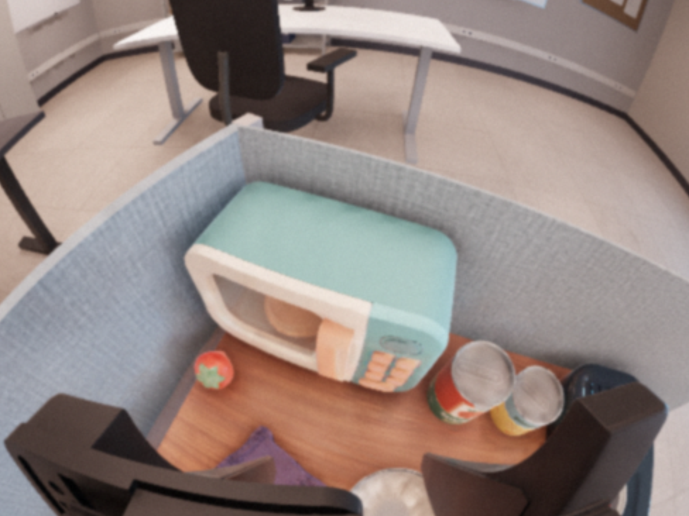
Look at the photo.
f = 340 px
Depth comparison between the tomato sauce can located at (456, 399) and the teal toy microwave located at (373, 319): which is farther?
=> the tomato sauce can
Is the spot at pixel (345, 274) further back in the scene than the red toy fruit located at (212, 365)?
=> nope
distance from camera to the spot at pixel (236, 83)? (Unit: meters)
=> 1.048 m
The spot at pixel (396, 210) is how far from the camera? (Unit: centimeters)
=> 29.3 cm
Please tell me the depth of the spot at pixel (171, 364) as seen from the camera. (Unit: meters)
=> 0.361 m
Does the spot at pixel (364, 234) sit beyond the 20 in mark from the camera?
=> nope
